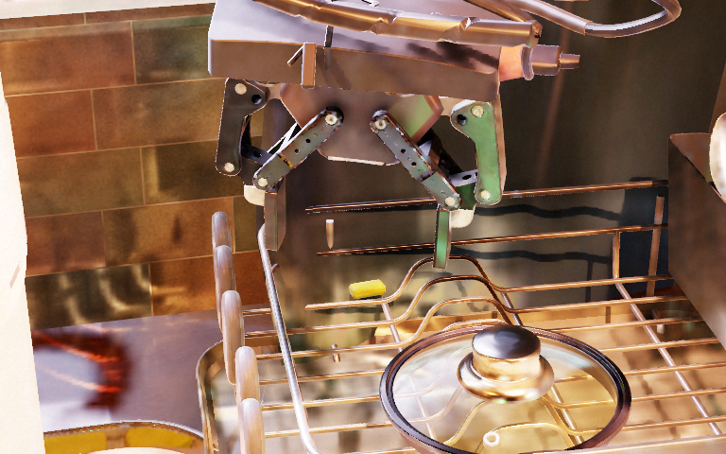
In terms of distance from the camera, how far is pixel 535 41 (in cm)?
60.9

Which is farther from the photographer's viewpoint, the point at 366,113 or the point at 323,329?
the point at 323,329

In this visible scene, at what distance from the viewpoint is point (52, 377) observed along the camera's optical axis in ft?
3.539

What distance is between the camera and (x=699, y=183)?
1.013m

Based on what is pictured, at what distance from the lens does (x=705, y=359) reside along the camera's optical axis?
108.1 centimetres

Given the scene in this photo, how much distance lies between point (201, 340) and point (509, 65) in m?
0.525

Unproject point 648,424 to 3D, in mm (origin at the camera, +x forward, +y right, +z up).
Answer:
(934, 179, -123)

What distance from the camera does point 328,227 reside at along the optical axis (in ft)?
3.469

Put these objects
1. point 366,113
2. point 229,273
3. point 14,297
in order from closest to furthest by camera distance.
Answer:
point 14,297 → point 366,113 → point 229,273

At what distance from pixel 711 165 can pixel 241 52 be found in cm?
43.3

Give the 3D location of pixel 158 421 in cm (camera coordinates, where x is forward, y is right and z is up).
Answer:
(103.0, -14.1, -13.4)

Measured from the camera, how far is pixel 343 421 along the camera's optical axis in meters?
1.011

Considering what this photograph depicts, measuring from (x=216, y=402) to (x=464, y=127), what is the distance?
354 mm

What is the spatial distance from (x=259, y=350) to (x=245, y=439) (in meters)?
0.304

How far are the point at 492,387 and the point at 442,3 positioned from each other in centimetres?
29.9

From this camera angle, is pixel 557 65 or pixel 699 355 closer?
pixel 557 65

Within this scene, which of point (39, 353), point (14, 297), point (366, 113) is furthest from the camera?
point (39, 353)

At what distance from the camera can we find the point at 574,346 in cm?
96.5

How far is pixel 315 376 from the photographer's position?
0.983 metres

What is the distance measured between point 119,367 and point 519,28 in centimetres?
57.4

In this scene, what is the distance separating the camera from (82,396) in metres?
1.057

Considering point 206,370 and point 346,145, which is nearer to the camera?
point 346,145

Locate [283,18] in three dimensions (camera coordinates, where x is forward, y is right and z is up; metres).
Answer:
(0.669, -0.036, 0.094)
